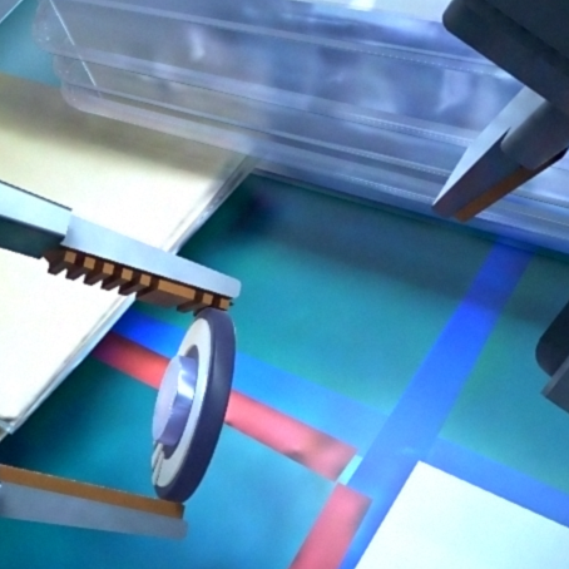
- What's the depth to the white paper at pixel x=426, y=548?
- 338 mm
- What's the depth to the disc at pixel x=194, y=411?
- 182 mm
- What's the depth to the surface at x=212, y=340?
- 187 mm
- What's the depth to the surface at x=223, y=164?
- 458 mm
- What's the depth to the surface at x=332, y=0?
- 369 mm
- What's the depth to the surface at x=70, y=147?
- 498 mm
